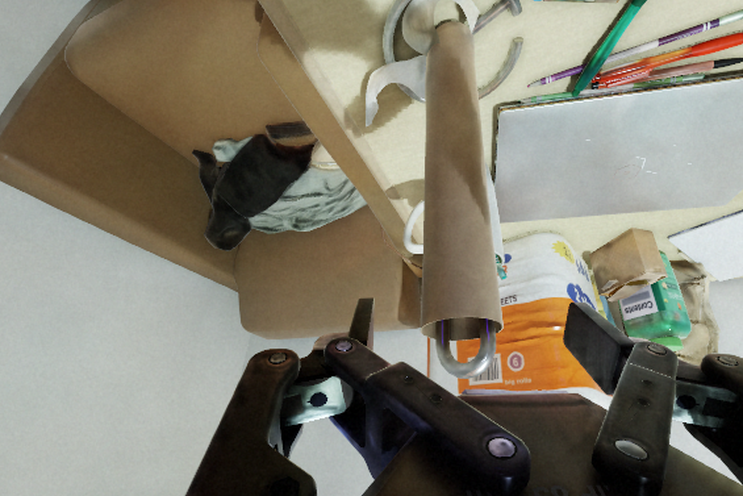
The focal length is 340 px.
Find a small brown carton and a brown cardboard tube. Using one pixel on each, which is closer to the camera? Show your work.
Small brown carton: at (620, 259), depth ≈ 63.4 cm
Brown cardboard tube: at (450, 119), depth ≈ 25.7 cm
Compare the depths: 25.7 < 63.4
Closer: brown cardboard tube
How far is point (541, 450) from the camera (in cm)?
7.5
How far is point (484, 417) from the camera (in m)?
0.074
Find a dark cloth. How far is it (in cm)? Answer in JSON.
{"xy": [228, 190], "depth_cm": 88.8}
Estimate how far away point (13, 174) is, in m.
0.659
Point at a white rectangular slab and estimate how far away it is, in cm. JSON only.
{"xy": [722, 242], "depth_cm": 64.2}
